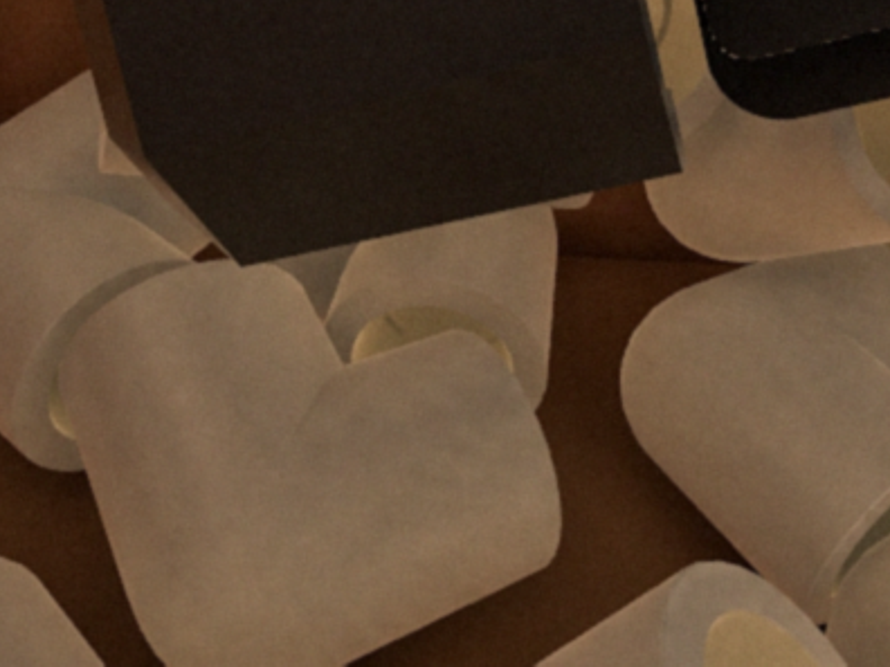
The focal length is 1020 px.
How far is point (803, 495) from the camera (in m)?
0.13
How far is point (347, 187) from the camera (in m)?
0.07
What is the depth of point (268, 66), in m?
0.06
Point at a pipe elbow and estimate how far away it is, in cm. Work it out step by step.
Pixel: (295, 490)
Edges: (101, 519), (516, 381)
Size in the image = √((516 − 101)² + (519 − 381)²) = 437 px
True size ≈ 4.9 cm
Distance = focal length × true size / size in the image = 1020 × 4.9 / 437 = 11.4 cm
